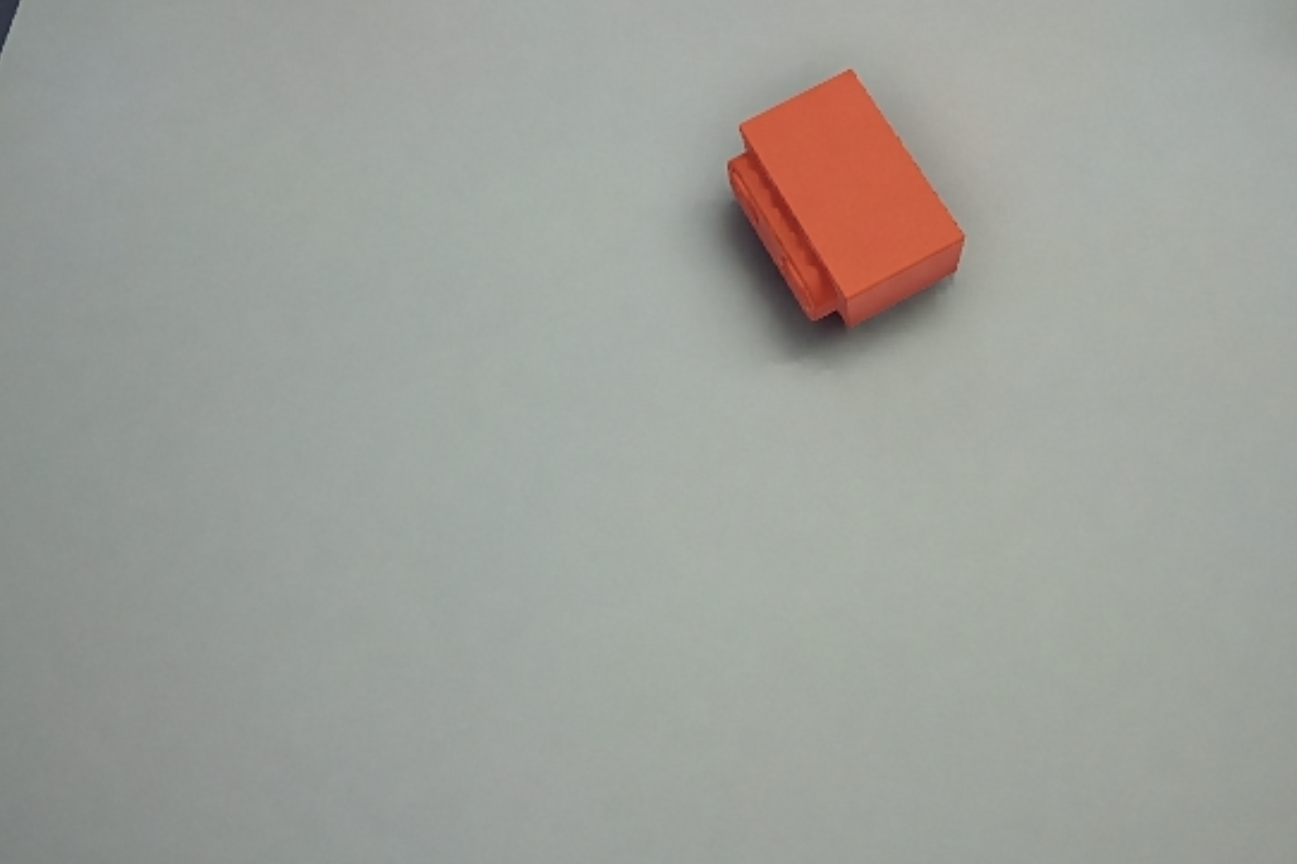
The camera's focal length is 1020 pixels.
> Does the small orange block near (833, 190) fit in 1 centimeter of space side to side?
A) Yes
B) No
B
